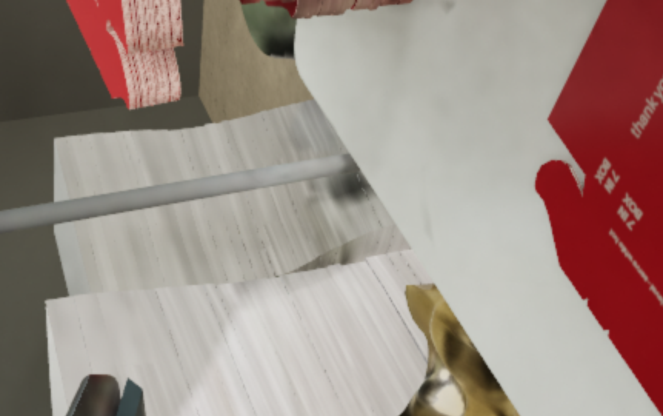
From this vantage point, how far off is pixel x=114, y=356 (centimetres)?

114.0 centimetres

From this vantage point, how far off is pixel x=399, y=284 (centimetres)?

129.8 centimetres

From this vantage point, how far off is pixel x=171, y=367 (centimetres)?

115.3 centimetres

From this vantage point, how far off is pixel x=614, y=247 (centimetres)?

51.4 centimetres

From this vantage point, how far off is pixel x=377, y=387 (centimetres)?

116.7 centimetres

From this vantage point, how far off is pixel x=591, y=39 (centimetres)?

50.2 centimetres

